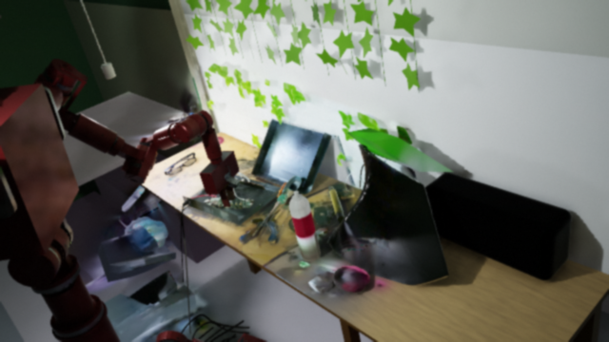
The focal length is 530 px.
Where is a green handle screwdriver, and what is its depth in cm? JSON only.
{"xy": [294, 185], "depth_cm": 169.2}
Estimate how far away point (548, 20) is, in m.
1.030
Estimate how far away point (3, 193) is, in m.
1.049
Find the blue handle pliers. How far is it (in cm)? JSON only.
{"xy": [270, 225], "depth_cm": 158.5}
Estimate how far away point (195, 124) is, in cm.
150.7
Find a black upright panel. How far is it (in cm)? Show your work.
Pixel: (391, 227)
Opposite edges: (353, 205), (558, 270)
Apparent span = √((558 - 353)² + (270 - 205)²) = 215 px
Physical span ≈ 50.2 cm
Distance = focal length × physical span / apparent span = 530 × 50.2 / 215 = 123.7 cm
